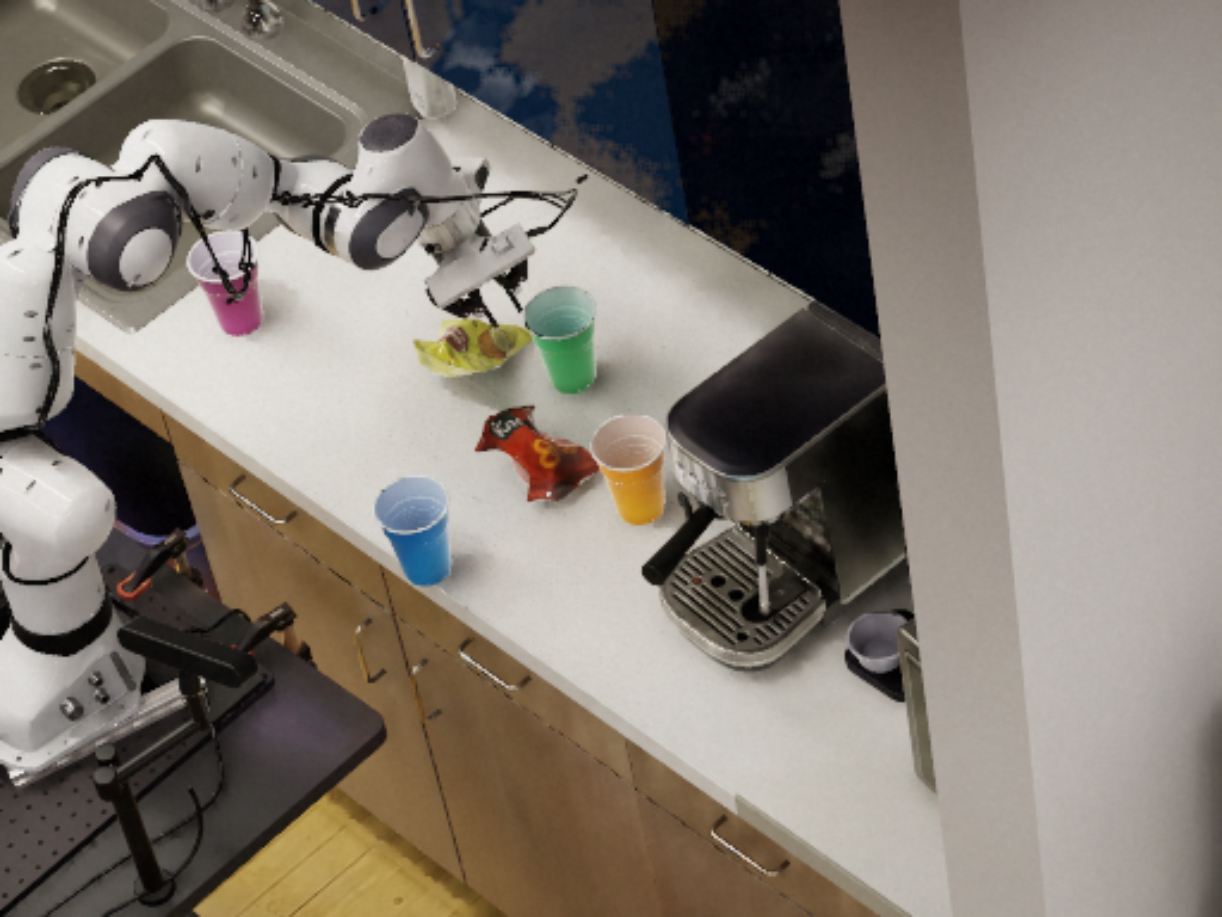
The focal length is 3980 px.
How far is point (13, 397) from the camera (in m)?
4.350
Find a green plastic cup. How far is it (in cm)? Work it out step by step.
Position in the image: (564, 328)
Edge pixels: (559, 286), (559, 391)
Size in the image = 391 − 286 = 105 px
Physical size ≈ 13.1 cm
Distance = focal length × physical size ÷ size in the image = 3980 × 13.1 ÷ 105 = 496.6 cm
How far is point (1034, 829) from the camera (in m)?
3.368
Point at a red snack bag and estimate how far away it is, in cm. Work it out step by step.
Position in the image: (574, 462)
Edge pixels: (495, 415), (572, 489)
Size in the image = √((572 − 495)² + (489 − 415)²) = 107 px
Physical size ≈ 13.0 cm
Distance = focal length × physical size ÷ size in the image = 3980 × 13.0 ÷ 107 = 483.6 cm
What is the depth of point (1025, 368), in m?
2.988
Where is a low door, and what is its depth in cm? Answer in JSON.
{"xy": [574, 808], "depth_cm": 496.9}
